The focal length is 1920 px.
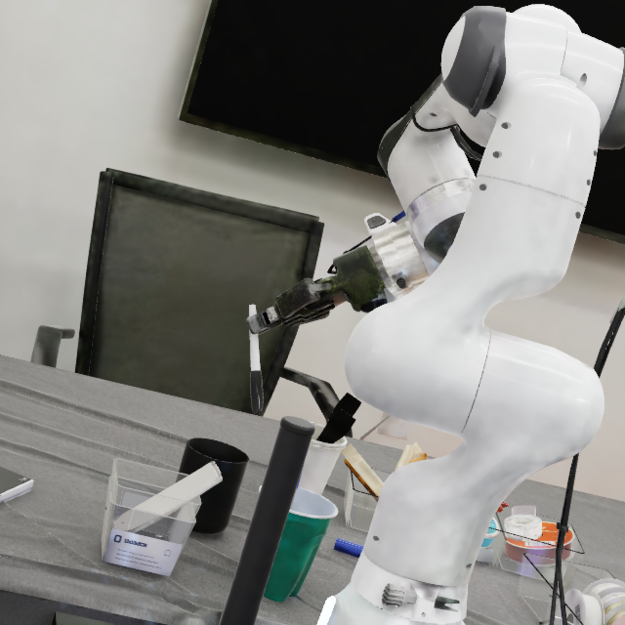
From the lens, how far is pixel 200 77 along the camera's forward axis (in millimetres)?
3955

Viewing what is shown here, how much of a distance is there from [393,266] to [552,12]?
456mm

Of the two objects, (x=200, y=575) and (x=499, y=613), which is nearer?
(x=200, y=575)

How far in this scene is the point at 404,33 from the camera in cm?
400.1

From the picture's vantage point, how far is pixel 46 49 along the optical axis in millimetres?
4026

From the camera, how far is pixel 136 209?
3643 millimetres

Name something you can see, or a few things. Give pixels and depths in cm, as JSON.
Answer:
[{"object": "clear case", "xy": [151, 555], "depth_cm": 223.3}, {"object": "white marker", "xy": [254, 380], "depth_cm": 239.8}, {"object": "wooden block", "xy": [360, 468], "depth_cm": 263.1}, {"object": "clear square container", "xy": [136, 492], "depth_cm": 220.4}]

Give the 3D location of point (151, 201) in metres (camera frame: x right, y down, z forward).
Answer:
(-0.305, -0.211, 3.660)

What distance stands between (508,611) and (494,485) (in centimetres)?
68.2

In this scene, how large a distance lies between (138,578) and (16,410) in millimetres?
549

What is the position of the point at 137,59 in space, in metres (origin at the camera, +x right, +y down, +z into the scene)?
(-0.370, -0.535, 4.062)

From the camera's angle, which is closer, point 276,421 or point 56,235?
point 276,421

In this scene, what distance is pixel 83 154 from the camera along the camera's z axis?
161.26 inches

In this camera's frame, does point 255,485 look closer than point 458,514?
No

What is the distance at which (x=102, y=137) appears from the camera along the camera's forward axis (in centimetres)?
409.3

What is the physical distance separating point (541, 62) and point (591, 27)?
7.294 ft

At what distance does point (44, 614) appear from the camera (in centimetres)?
207.2

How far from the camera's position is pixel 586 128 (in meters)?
1.84
